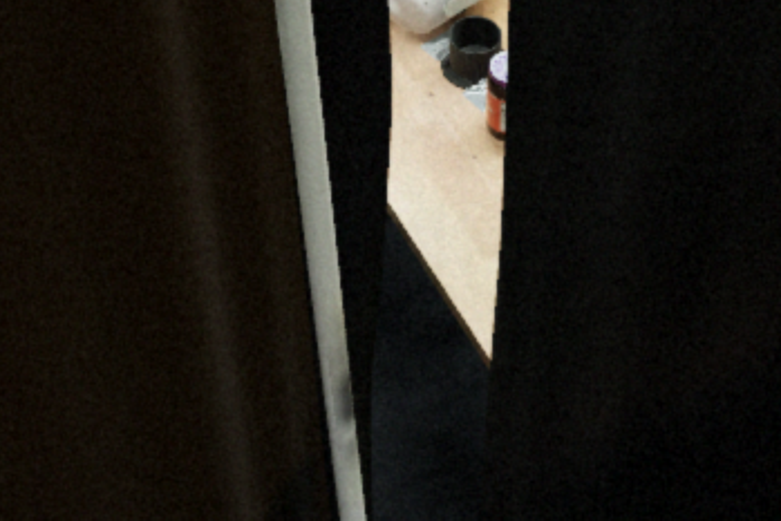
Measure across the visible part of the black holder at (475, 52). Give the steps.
True span ≈ 11.0 cm
Edges: (449, 81), (490, 20)
Span in pixels = √((490 - 449)² + (81 - 20)²) = 73 px
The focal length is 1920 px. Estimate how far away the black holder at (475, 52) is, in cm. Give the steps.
Depth = focal length × true span / span in pixels = 1920 × 11.0 / 73 = 289.3 cm
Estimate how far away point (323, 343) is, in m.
1.843
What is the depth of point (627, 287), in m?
2.236
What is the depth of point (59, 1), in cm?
145.4
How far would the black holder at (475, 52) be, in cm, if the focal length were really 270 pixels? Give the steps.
Depth = focal length × true span / span in pixels = 270 × 11.0 / 73 = 40.7 cm
